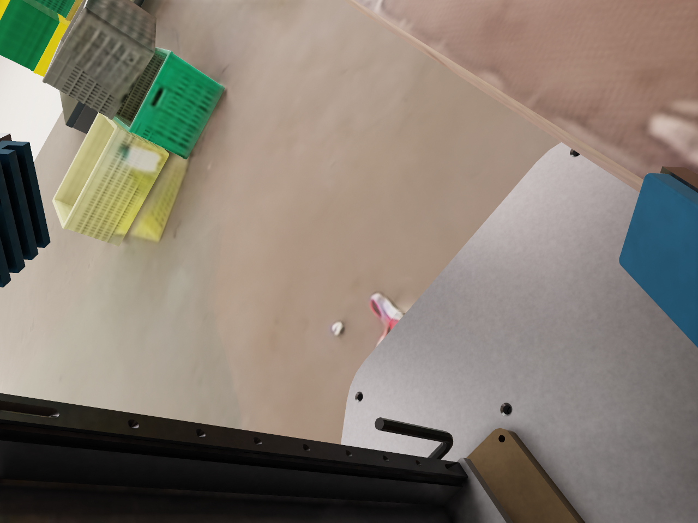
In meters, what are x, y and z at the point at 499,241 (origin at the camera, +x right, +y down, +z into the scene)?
(0.161, -0.022, 0.606)

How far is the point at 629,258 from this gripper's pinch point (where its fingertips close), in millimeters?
46

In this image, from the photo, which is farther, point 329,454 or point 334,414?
point 334,414

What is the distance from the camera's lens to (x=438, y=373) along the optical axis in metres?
0.61

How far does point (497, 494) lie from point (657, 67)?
0.42m

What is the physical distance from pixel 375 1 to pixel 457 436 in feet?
1.36

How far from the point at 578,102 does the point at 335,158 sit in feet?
4.60

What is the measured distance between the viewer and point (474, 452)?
1.743 ft

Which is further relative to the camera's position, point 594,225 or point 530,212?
point 530,212

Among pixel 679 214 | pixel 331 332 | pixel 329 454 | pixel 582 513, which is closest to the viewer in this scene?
pixel 679 214

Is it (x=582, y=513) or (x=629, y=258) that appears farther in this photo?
(x=582, y=513)

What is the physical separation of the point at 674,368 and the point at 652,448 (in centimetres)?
6.6

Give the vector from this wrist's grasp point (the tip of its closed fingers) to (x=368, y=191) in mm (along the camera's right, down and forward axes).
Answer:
(52, -169, 1345)

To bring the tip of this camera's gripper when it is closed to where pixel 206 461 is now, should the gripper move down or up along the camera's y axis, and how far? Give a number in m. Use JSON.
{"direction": "down", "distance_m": 0.121}

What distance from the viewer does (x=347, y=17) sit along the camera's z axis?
1.79 meters

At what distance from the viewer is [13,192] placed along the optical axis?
7.8 centimetres

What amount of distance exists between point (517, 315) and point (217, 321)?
1314 millimetres

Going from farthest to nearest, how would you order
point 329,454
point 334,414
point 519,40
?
point 334,414 > point 329,454 > point 519,40

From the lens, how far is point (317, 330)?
139.5 centimetres

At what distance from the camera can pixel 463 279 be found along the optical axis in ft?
2.04

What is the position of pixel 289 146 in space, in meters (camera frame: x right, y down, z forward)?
(-0.186, -0.360, 1.777)

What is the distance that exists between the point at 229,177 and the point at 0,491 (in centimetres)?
180.7

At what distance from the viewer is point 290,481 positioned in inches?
14.35

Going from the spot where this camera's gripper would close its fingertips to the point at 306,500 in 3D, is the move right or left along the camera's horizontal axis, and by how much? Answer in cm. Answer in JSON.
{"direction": "left", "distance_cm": 2.8}

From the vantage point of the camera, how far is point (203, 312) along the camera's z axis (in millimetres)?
1818

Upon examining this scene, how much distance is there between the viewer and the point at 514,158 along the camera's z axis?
3.746 ft

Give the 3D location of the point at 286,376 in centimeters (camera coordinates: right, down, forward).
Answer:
(-15.7, 28.8, 142.2)
